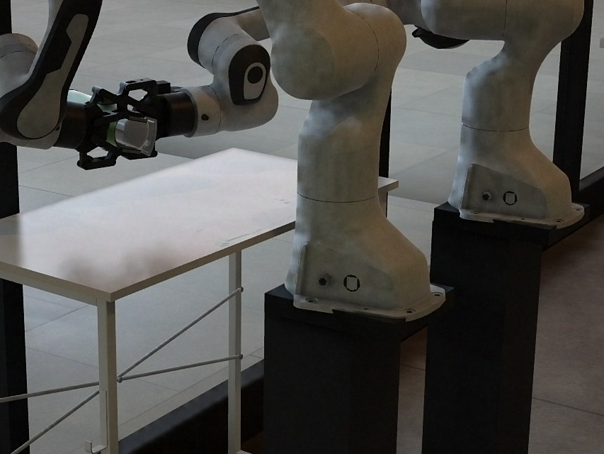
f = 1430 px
### If I'm looking through this camera, how far away is pixel (216, 103)? I need it in centimeters. Number only.
251

### What's the camera depth reading for pixel (526, 349)? I need it in centimeters. Number only.
246

### In three-dimensional space, how far apart are pixel (526, 349) and pixel (409, 313)? I need it in centimeters. Number only.
64

### Is pixel (541, 250) nearer than 100 centimetres to the camera or not? Write 1 for yes and 0 for no.
0

### Depth difference? pixel (557, 363) vs. pixel (409, 313). I need it in centimeters. Number only.
192

### Tell me the distance from the camera to pixel (491, 272). I need it in centimeters. Number only.
235

